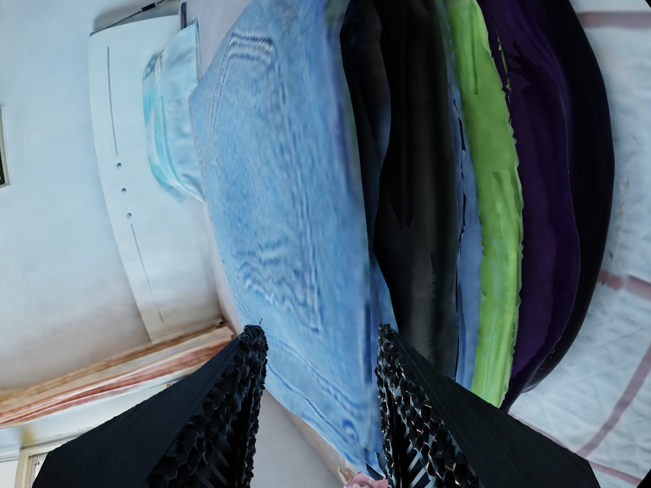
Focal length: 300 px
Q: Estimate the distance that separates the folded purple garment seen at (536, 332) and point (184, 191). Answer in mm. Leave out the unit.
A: 1327
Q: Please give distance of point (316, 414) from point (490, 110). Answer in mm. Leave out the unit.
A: 213
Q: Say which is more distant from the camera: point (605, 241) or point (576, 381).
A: point (576, 381)
